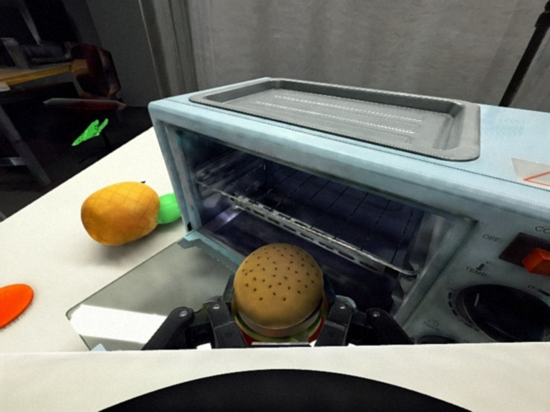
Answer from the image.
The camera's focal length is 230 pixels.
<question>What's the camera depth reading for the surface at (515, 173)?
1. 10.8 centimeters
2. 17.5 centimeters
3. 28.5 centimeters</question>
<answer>1</answer>
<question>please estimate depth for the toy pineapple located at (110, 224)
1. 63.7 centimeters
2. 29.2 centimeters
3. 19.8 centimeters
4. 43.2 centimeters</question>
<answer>2</answer>
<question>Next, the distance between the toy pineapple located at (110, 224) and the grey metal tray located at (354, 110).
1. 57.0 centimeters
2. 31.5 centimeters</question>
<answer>2</answer>
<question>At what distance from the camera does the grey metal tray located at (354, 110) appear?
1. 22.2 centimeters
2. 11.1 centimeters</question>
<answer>1</answer>
